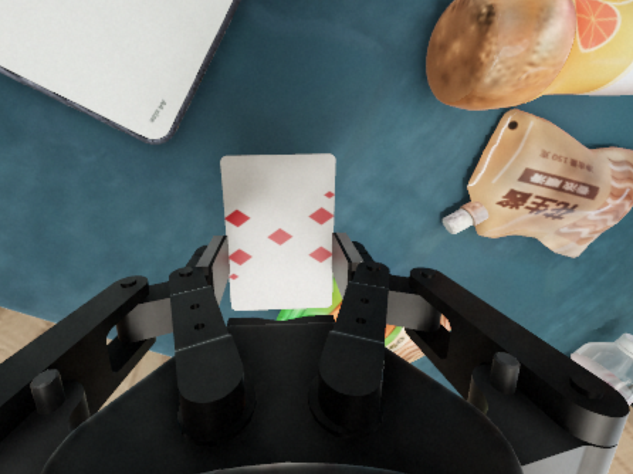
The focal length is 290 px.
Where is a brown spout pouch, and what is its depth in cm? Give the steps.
Location: (586, 196)
Endpoints: (536, 238), (572, 137)
Span in the image = √((572 − 536)² + (238 − 137)²) = 107 px
True span ≈ 9.6 cm
Distance from the camera = focal length × true span ÷ span in the image = 290 × 9.6 ÷ 107 = 26.0 cm
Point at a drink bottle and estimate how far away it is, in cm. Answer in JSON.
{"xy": [630, 29], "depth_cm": 15.3}
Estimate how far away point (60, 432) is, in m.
0.059
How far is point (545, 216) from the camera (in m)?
0.257
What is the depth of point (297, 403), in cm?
5.8
